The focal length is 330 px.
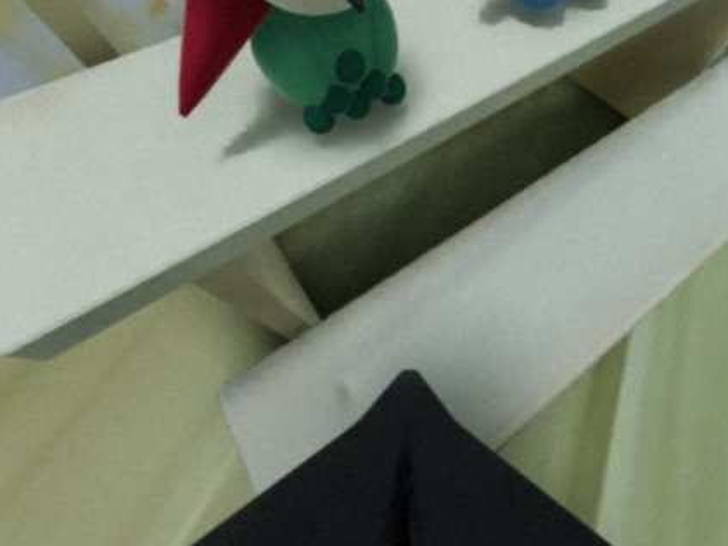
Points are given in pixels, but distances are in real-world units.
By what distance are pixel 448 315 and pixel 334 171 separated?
65mm

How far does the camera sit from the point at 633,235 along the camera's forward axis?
0.11 m

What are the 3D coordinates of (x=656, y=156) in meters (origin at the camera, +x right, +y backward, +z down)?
(0.126, -0.118, -0.050)

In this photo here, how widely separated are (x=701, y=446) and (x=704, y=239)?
0.09m

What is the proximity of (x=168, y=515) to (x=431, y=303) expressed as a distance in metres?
0.13

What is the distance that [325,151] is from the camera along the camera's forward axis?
0.216 feet

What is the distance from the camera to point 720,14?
0.12m

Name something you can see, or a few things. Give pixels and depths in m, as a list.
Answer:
- red headed figurine [325, 40]: 0.052 m

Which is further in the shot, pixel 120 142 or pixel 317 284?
pixel 317 284

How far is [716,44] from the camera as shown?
0.13 metres

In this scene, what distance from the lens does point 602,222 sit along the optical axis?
0.11 m

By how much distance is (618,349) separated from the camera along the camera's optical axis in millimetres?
139

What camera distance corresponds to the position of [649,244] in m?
0.10

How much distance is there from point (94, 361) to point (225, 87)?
15.7 cm

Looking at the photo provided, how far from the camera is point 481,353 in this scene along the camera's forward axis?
10.2cm

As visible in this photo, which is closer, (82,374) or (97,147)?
(97,147)

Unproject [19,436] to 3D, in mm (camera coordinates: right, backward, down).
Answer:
(-139, -171, 66)

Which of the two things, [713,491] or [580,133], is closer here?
[713,491]
